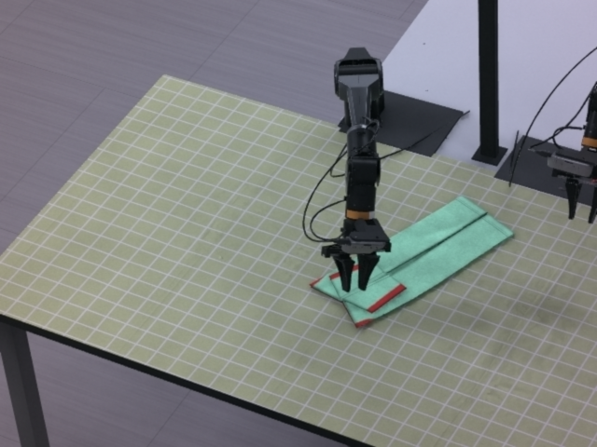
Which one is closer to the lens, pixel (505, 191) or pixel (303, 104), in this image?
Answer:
pixel (505, 191)
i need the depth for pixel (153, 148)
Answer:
4.81 metres
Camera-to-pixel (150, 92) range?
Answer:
4.95 metres
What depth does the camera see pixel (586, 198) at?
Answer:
4.60 metres
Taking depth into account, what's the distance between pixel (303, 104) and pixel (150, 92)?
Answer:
1.16 metres
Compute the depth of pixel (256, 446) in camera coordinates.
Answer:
5.15 metres
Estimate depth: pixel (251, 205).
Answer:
4.65 metres
